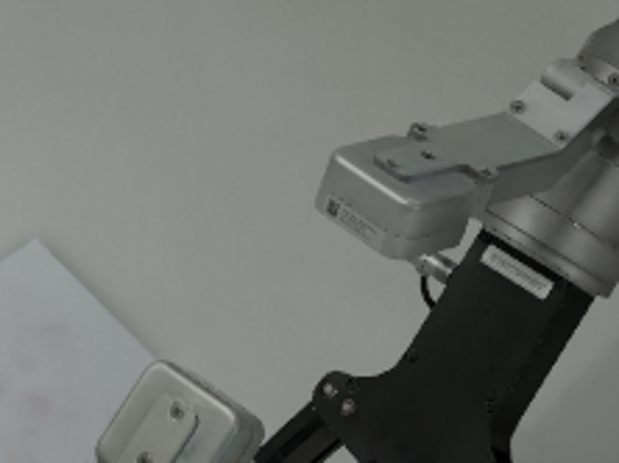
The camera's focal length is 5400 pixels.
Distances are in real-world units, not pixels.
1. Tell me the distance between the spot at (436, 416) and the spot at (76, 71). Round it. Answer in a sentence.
The direct distance between the spot at (436, 416) and the spot at (76, 71) works out to 0.3 metres.
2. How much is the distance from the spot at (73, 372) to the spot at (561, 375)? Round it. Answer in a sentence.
Between the spot at (73, 372) and the spot at (561, 375), the distance is 0.2 metres.
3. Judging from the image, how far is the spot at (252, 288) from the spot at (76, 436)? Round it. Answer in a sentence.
A straight line from the spot at (252, 288) to the spot at (76, 436) would be 0.1 metres long.
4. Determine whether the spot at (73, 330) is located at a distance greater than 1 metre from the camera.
Yes
